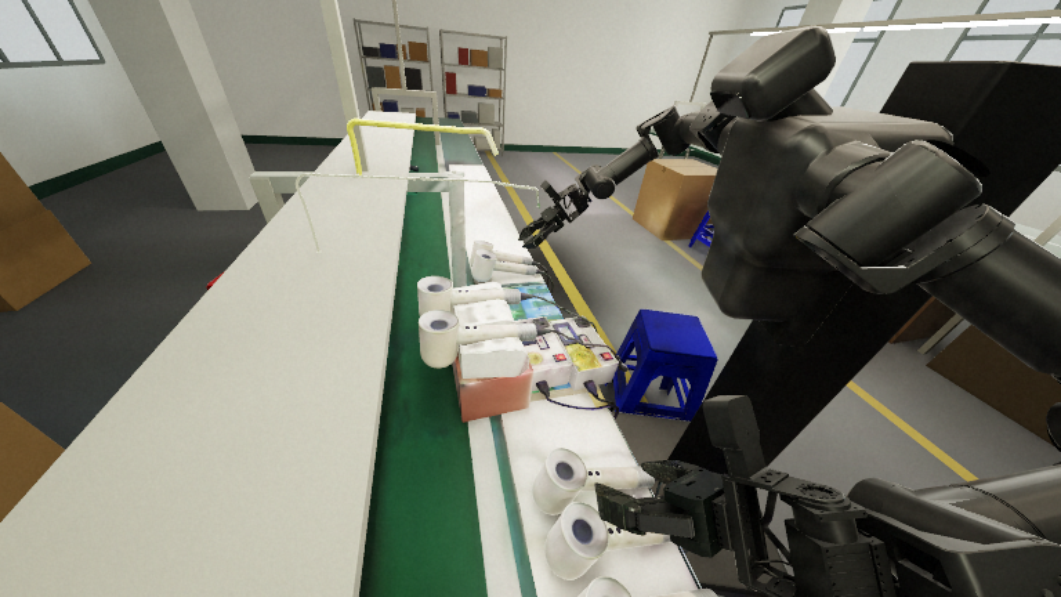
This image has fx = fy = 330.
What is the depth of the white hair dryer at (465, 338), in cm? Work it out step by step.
Physical size ≈ 24.1 cm
Opposite edges: (419, 338), (535, 338)
Size in pixels = 535 − 419 = 116 px
Distance from the camera = focal length × physical size ÷ size in pixels = 330 × 24.1 ÷ 116 = 68.6 cm
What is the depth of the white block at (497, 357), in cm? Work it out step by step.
Physical size ≈ 14.6 cm
Opposite edges: (458, 359), (528, 356)
Size in pixels = √((528 − 458)² + (359 − 356)²) = 70 px
Distance from the camera = focal length × physical size ÷ size in pixels = 330 × 14.6 ÷ 70 = 68.8 cm
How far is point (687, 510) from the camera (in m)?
0.348
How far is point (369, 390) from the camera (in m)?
0.315
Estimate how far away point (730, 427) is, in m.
0.325
